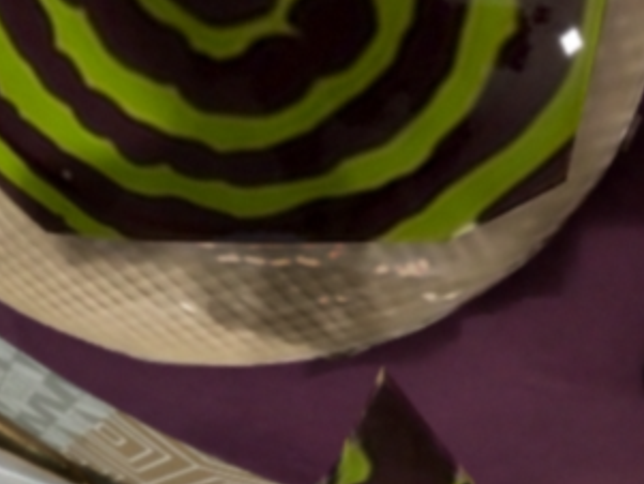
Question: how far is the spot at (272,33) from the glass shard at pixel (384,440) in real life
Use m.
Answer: 0.071 m.

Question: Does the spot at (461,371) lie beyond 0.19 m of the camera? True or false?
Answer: False.

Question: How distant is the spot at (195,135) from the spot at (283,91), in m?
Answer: 0.018 m.

